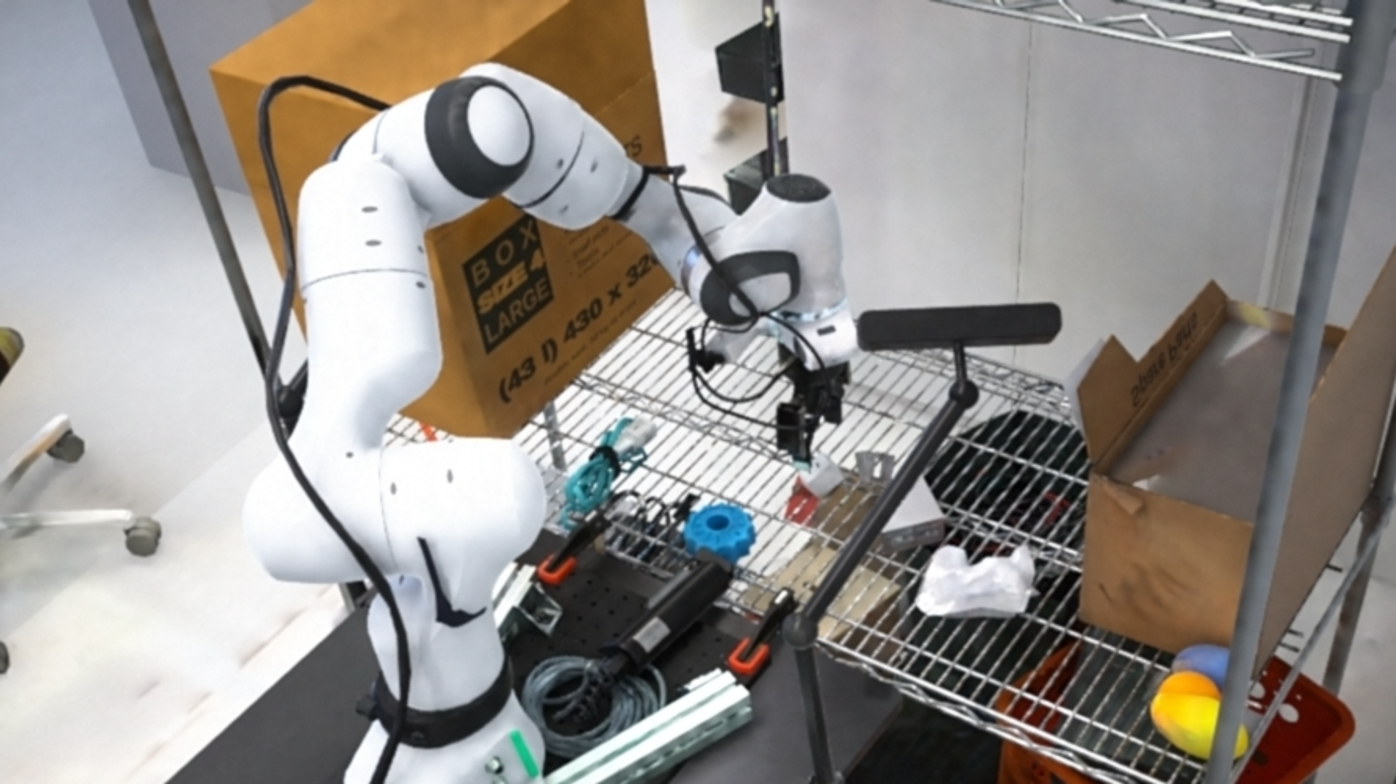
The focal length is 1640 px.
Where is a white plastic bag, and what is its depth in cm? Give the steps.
Location: (1007, 578)
Edges: (921, 583), (1032, 581)
Size in pixels = √((1032 - 921)² + (583 - 581)²) = 111 px
Actual size ≈ 12.0 cm
Distance = focal length × actual size / size in pixels = 1640 × 12.0 / 111 = 177.3 cm
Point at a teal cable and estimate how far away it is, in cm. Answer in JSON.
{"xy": [645, 432], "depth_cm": 204.0}
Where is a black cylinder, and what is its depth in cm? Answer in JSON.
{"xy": [664, 625], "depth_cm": 173.3}
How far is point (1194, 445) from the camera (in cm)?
169.2
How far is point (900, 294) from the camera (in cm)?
301.2
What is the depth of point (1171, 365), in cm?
174.5
